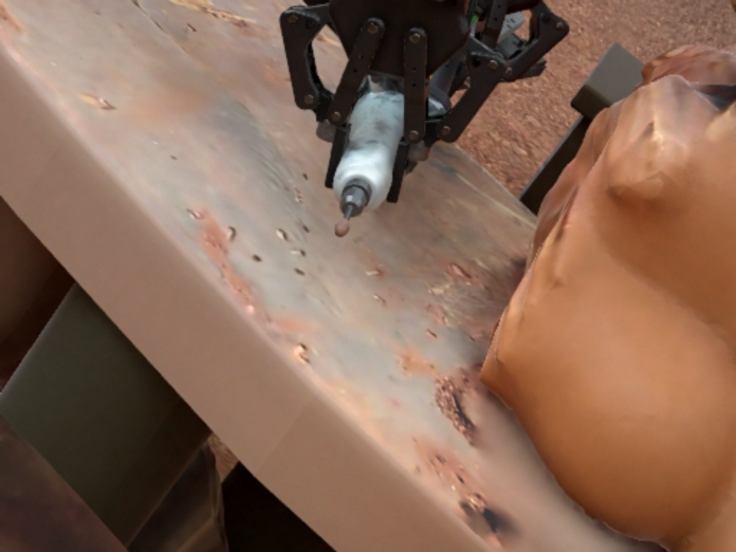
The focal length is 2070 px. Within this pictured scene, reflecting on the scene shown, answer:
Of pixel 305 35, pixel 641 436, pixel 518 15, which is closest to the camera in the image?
pixel 641 436

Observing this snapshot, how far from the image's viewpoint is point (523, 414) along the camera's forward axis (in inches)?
46.68

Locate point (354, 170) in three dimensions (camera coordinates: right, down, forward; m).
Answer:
(-0.008, -0.062, 1.205)

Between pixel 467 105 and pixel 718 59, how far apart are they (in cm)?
19.1

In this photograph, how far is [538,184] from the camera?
2171mm

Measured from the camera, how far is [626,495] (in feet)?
3.732

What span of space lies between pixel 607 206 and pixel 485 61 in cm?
11.3

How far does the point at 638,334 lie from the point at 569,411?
0.059 m

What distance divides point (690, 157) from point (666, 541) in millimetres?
217

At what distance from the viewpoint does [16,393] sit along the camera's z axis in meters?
1.235

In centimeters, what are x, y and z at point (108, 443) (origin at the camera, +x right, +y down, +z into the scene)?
(-15.1, 9.8, 120.5)

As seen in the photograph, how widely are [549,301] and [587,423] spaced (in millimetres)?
74

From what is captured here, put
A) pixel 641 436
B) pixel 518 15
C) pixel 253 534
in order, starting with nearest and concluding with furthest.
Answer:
pixel 641 436
pixel 253 534
pixel 518 15

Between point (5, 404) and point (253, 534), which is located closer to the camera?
point (5, 404)

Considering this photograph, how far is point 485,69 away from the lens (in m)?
1.205

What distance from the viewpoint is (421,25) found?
1.206 meters

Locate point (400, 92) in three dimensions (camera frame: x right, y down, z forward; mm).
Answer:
(20, -115, 1302)

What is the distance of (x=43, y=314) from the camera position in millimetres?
1401

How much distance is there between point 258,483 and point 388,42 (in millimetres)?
365

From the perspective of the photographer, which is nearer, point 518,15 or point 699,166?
point 699,166

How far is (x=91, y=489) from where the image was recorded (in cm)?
122.2

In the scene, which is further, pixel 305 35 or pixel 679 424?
pixel 305 35

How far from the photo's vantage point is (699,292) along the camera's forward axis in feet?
3.859
